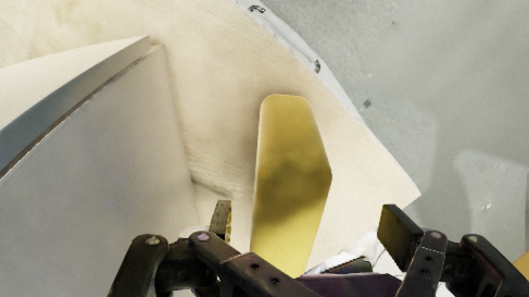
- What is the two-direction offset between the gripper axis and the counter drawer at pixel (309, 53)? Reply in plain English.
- Move 4.8 cm to the right and 11.1 cm up to align with the counter drawer at pixel (309, 53).
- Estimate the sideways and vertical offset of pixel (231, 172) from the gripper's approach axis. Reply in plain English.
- The in-plane displacement from the gripper axis to pixel (231, 172) amounts to 5.9 cm to the left and 5.4 cm down.
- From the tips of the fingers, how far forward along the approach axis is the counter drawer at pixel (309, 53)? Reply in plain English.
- 26.4 cm along the approach axis.
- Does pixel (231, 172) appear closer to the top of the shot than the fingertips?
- Yes.
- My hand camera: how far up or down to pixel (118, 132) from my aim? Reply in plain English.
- 3.4 cm up in the wrist view.
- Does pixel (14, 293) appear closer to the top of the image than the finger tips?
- No.
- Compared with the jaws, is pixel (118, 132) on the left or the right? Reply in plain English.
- That's left.
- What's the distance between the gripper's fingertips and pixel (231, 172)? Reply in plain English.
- It measures 25.2 cm.
